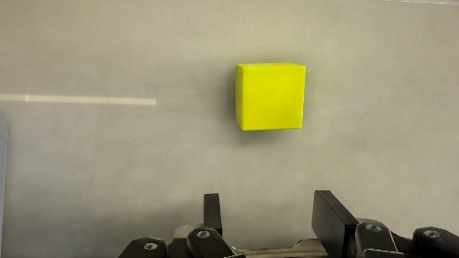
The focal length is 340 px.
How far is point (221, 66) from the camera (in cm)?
17.1
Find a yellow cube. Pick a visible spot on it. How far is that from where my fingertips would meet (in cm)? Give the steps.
Where the fingertips would meet: pixel (264, 207), depth ≈ 17.1 cm
Yellow cube: pixel (259, 96), depth ≈ 15.0 cm
Forward = object depth − fingertip depth = 15.0 − 17.1 = -2.1 cm
Right of the fingertips ≈ -0.5 cm
Down from the fingertips ≈ -5.1 cm
Straight-line distance = √(forward² + right² + down²) = √((-2.1)² + (-0.5)² + (-5.1)²) = 5.5 cm
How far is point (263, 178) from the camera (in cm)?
19.4
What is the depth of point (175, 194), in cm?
19.5
